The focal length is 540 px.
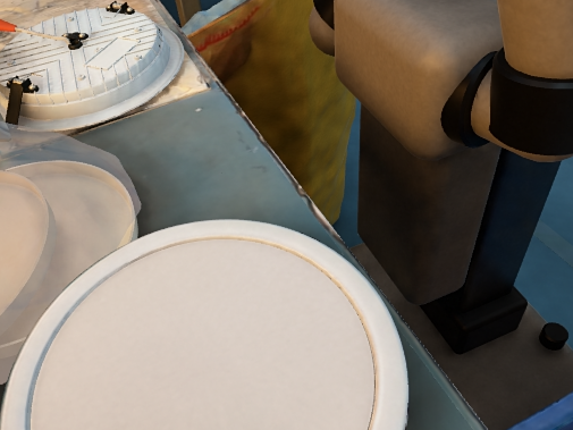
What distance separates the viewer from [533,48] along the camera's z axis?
395 mm

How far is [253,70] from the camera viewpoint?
0.920 m

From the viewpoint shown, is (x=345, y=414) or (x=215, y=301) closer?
(x=345, y=414)

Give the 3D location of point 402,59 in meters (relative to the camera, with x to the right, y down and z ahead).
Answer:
(0.101, -0.137, 0.483)

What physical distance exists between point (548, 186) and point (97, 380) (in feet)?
2.202

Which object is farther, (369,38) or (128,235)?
(369,38)

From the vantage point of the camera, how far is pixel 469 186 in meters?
0.599

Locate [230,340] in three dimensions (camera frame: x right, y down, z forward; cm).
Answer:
(-2.6, 5.8, 24.5)

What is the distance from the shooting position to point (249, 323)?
0.821 ft

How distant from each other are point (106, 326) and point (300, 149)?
831 millimetres

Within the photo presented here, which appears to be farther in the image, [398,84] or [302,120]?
[302,120]

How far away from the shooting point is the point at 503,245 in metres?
0.796

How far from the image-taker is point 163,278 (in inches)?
10.71

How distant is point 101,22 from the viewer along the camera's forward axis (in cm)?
48.1

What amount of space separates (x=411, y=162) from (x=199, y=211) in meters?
0.322

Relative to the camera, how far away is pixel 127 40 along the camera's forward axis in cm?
45.6

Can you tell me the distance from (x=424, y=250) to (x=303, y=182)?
500 millimetres

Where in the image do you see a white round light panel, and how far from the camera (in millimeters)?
(100,58), 439 millimeters
